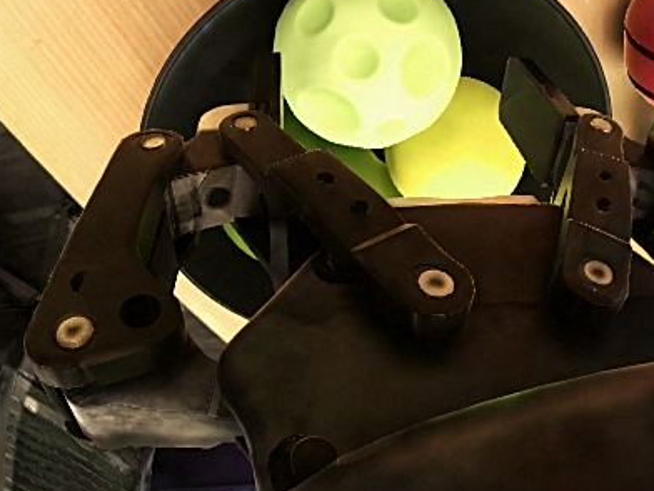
What is the Euclidean distance between the pale green dimpled ball near x=347, y=55 and pixel x=434, y=384? A rough figure will do.
approximately 0.11 metres
Tell me if pixel x=424, y=219 is farther away than pixel x=442, y=136.
nope
Please determine whether the pale green dimpled ball near x=347, y=55 is closer to the camera than pixel x=204, y=106.
yep
Estimate the distance that separates pixel x=424, y=219 and pixel x=481, y=117. A rough figure will do.
approximately 0.11 metres
Going by depth from the camera, is pixel x=481, y=117 the nearer one relative to pixel x=554, y=231?
nope
Check whether the distance from the camera to pixel x=434, y=384 is below 0.053 metres.
nope
